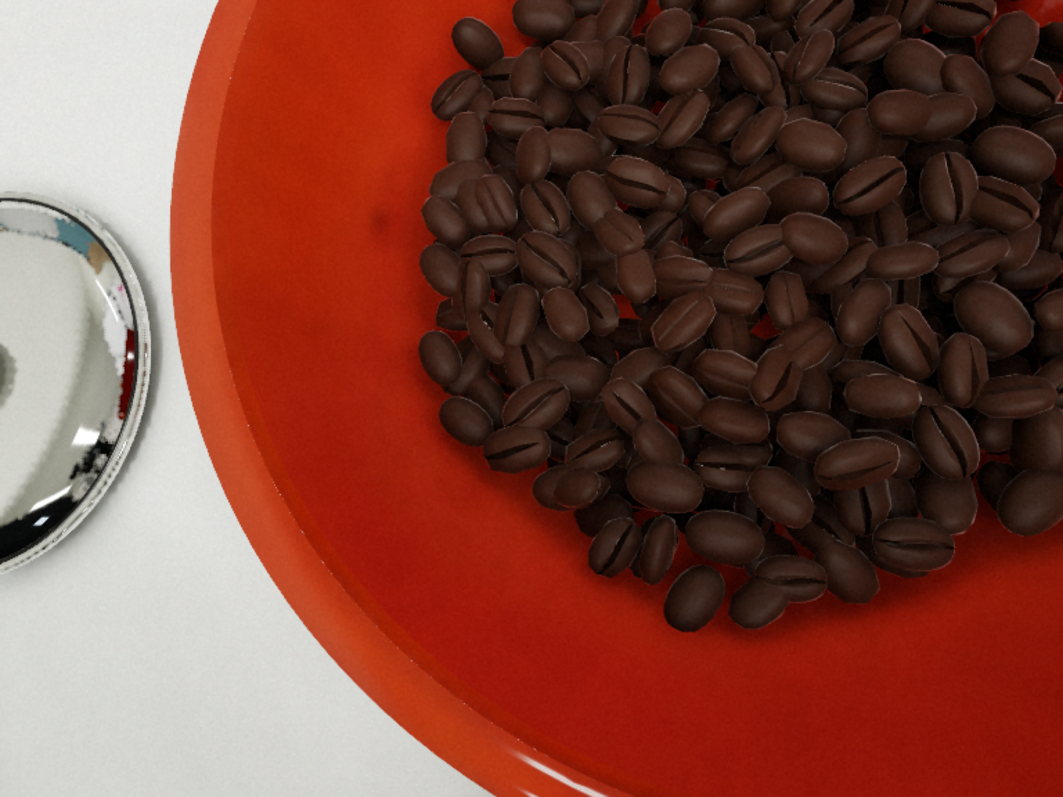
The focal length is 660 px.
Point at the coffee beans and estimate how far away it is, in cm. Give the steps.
Pixel: (710, 148)
Opposite edges: (658, 73), (768, 209)
Apparent size = √((768 - 658)² + (209 - 73)²) = 175 px
True size ≈ 2.9 cm
Depth = focal length × true size / apparent size = 660 × 2.9 / 175 = 10.9 cm
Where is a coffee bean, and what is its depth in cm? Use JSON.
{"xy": [993, 321], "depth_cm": 9.3}
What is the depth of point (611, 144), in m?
0.112
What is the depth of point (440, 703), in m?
0.072
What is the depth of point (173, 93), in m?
0.163
